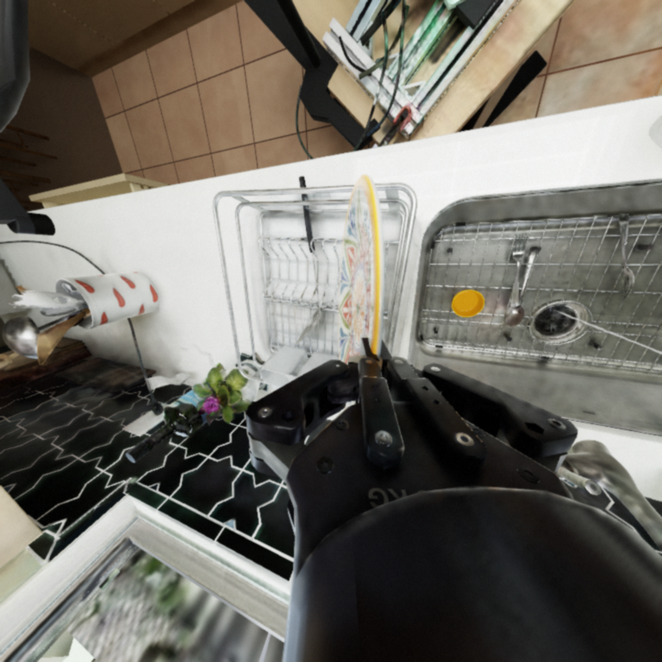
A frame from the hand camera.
### How much do the fingers need to go left or right to get in line with the silver dish rack near (237, 194)? Roughly is fine. Write numbers in words.
left by nineteen centimetres

### Would moving the gripper 61 centimetres in its pointing direction leave it still before the silver dish rack near (237, 194)?
no

